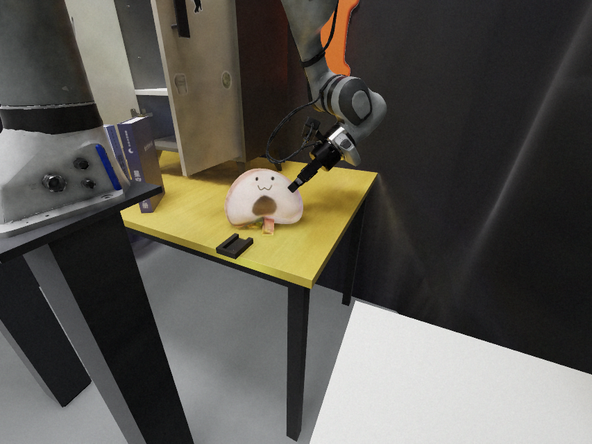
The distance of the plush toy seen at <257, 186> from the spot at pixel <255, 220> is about 10 centimetres.
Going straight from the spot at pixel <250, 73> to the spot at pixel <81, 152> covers 61 centimetres.
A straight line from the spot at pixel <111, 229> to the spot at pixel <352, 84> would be 60 centimetres long.
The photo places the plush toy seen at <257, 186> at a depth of 71 centimetres.
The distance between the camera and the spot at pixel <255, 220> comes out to 73 centimetres.
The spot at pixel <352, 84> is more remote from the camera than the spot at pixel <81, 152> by 28 centimetres.
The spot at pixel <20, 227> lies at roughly 31 centimetres from the camera.
